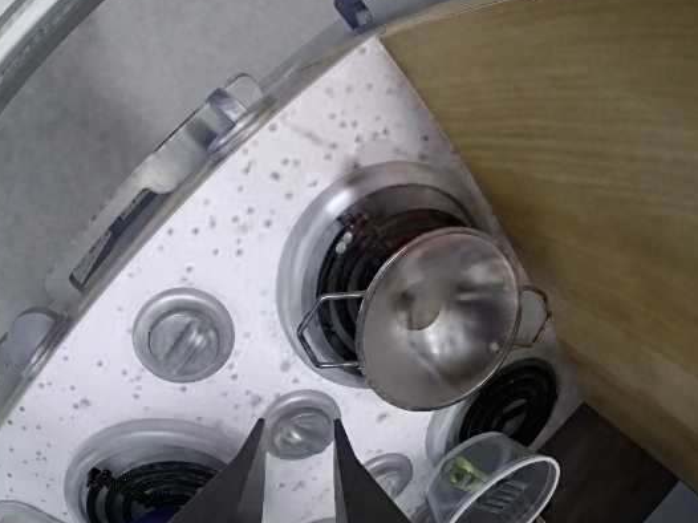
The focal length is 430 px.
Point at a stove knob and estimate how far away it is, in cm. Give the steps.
Position in the image: (189, 349)
Endpoints: (149, 341), (220, 341)
Span in pixels = 220 − 149 = 71 px
True span ≈ 3.5 cm
Depth = focal length × true span ÷ span in pixels = 430 × 3.5 ÷ 71 = 21.2 cm
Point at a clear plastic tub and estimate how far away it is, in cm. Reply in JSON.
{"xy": [454, 489], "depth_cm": 26.4}
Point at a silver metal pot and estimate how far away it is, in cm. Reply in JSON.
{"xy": [450, 304], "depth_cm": 23.6}
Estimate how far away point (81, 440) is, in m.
0.22
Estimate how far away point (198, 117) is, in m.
0.29
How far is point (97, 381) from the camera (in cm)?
21.0
